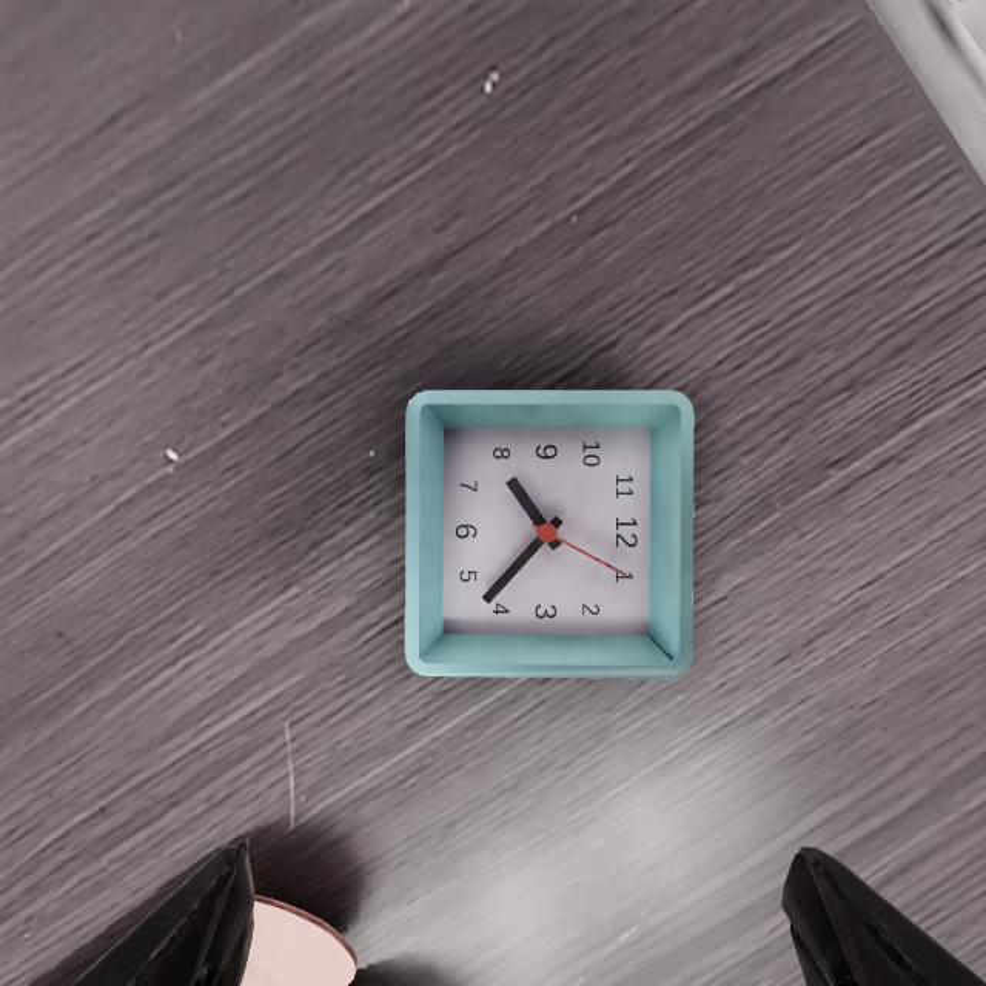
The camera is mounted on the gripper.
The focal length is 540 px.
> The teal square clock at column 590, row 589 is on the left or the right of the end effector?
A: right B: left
A
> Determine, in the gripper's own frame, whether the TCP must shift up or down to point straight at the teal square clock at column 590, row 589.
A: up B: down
A
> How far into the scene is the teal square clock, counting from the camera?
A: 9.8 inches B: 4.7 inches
B
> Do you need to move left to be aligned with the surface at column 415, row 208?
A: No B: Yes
B
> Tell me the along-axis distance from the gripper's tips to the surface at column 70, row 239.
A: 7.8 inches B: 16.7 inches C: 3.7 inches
C
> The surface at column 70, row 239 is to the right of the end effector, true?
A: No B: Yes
A
